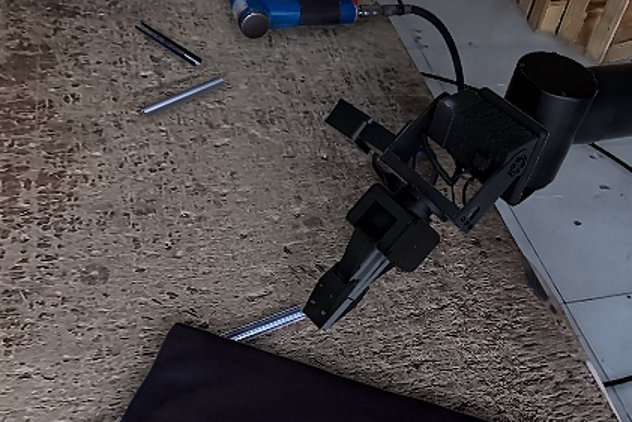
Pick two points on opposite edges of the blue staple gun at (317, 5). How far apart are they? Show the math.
True span: about 28.2 cm
Edge pixels: (229, 5), (411, 7)
Apparent span = sqrt((411 - 229)^2 + (7 - 5)^2) = 182 px
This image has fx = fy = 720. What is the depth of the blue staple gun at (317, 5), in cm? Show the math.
Distance from the camera = focal length * true span / apparent span = 720 * 28.2 / 182 = 111.6 cm
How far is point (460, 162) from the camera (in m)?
0.658
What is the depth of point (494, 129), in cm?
62.3
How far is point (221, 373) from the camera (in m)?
0.648
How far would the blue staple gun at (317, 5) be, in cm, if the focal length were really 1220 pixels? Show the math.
Distance from the camera = focal length * true span / apparent span = 1220 * 28.2 / 182 = 189.0 cm
